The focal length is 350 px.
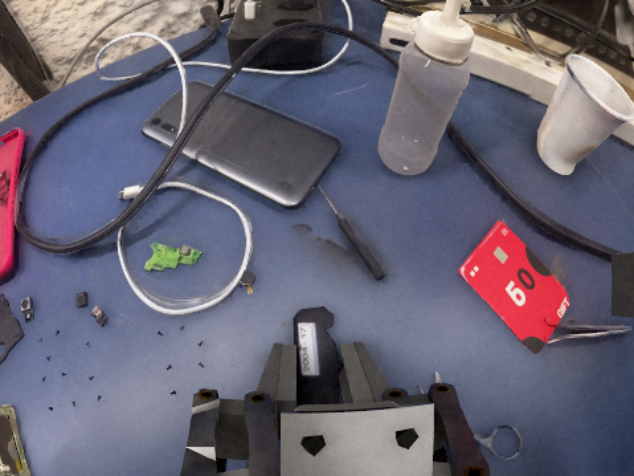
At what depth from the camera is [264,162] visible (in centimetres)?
24.0

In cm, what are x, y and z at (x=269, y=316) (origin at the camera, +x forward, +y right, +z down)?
(20.1, -2.8, 4.6)

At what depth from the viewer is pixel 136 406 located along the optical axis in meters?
0.170

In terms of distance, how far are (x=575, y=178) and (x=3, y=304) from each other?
49.5cm

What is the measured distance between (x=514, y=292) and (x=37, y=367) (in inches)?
12.82

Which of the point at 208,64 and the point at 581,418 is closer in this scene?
the point at 581,418

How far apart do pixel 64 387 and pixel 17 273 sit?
10.0cm

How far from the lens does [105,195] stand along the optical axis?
230 millimetres

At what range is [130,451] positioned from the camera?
0.517ft

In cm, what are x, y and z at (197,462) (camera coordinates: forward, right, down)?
(8.2, -3.3, 6.5)

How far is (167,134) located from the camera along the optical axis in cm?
24.9

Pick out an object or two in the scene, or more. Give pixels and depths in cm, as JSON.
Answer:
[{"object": "gray phone", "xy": [282, 141], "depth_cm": 25.0}, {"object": "small green circuit board", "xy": [174, 256], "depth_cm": 21.1}, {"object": "white disposable cup", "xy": [575, 133], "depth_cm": 22.0}, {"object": "black cable", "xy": [130, 214], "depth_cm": 19.2}]

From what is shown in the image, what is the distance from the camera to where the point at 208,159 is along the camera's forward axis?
0.787 feet

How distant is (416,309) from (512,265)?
0.078 meters

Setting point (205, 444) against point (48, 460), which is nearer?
point (205, 444)

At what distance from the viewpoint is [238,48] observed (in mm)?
275

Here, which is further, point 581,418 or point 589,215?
point 589,215

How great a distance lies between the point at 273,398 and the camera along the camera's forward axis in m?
0.127
